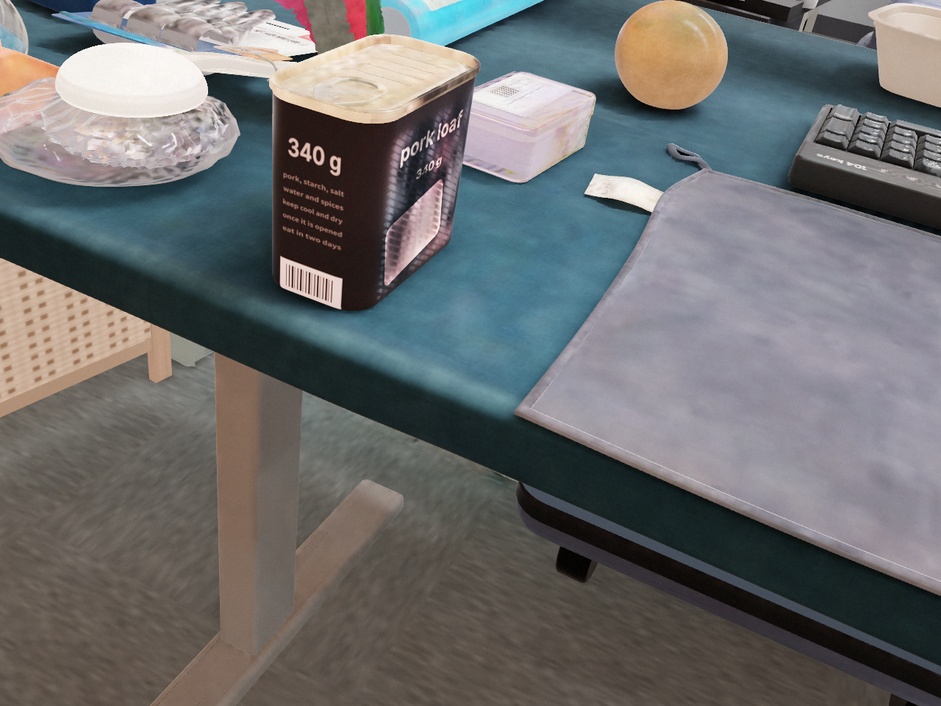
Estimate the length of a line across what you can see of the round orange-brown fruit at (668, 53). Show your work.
Actual span ≈ 7.3 cm
Opposite edges: (616, 41), (725, 68)
Span in the image = √((725 - 616)² + (68 - 41)²) = 112 px
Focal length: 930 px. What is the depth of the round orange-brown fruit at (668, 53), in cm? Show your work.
Depth = focal length × actual span / span in the image = 930 × 7.3 / 112 = 60.6 cm
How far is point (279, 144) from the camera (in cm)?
33.9
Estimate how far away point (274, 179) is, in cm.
35.0
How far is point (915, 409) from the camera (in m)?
0.36
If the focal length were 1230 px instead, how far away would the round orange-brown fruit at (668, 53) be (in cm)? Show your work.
Depth = focal length × actual span / span in the image = 1230 × 7.3 / 112 = 80.2 cm
